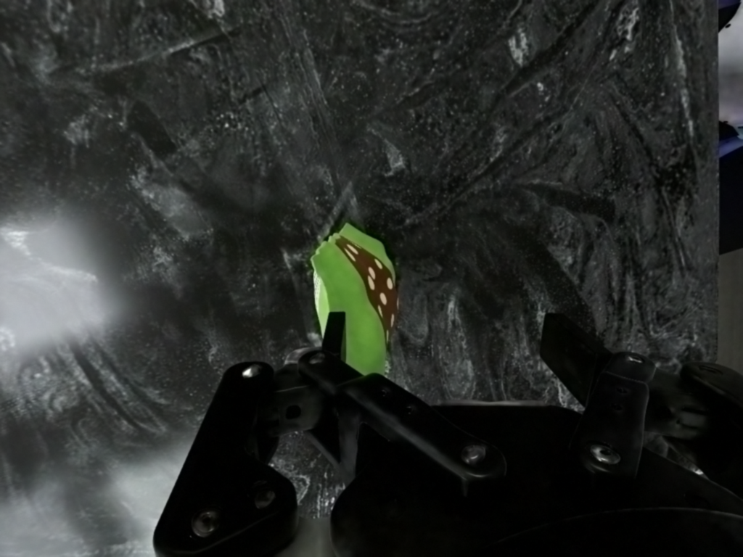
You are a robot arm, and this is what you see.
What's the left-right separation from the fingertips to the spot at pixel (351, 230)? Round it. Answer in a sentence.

Measured left/right from the fingertips, the spot at pixel (351, 230) sits 0.05 metres to the left.

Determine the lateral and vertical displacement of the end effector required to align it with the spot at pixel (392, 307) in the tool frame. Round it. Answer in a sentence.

To center the spot at pixel (392, 307) on the tool axis, the gripper moves 0.01 metres to the left and 0.05 metres down.

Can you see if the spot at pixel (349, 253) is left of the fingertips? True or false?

True

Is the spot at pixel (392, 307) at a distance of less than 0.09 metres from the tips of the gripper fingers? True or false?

False

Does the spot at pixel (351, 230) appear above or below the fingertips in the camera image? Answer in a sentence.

In the camera image, the spot at pixel (351, 230) is above the fingertips.

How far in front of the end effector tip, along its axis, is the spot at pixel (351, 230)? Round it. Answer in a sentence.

Moving straight along its axis, the tool tip reaches the level of the spot at pixel (351, 230) after 0.21 metres.

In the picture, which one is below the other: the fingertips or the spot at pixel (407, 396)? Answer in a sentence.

The spot at pixel (407, 396) appears below the fingertips in the picture.

